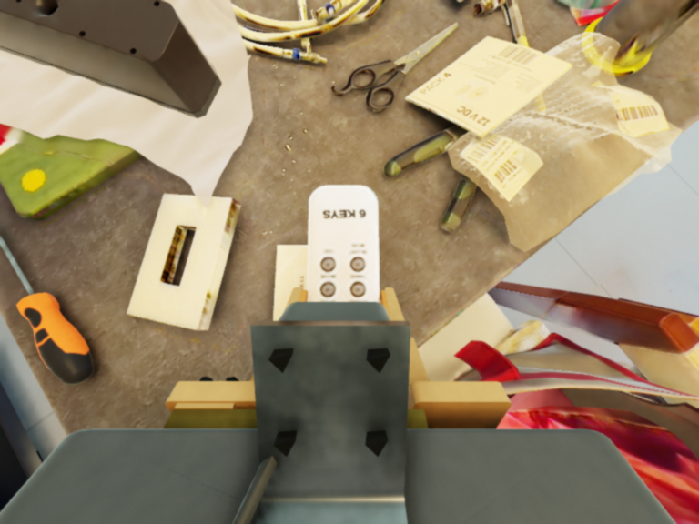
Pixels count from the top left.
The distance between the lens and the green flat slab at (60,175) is 23 centimetres.
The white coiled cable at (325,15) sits 24 centimetres from the camera.
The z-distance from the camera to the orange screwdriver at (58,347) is 20 centimetres.
